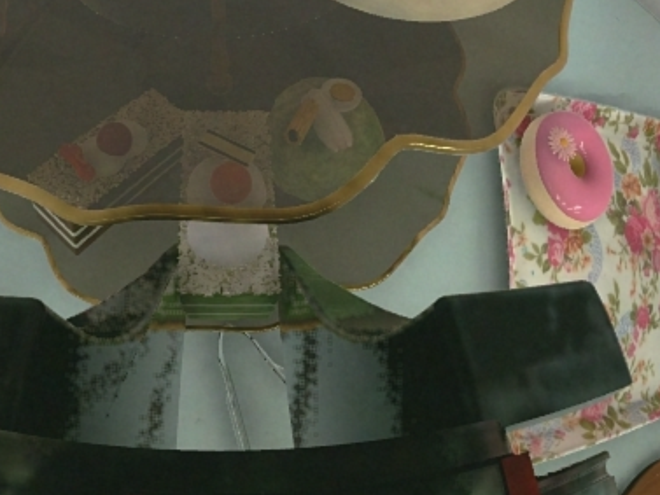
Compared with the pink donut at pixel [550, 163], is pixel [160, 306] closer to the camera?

yes

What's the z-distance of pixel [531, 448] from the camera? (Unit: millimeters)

about 216 mm

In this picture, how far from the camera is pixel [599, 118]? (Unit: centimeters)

about 25.9 cm

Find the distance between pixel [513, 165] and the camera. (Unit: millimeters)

about 243 mm

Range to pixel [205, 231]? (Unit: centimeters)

about 11.7 cm

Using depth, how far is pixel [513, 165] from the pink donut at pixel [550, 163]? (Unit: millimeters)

about 27 mm

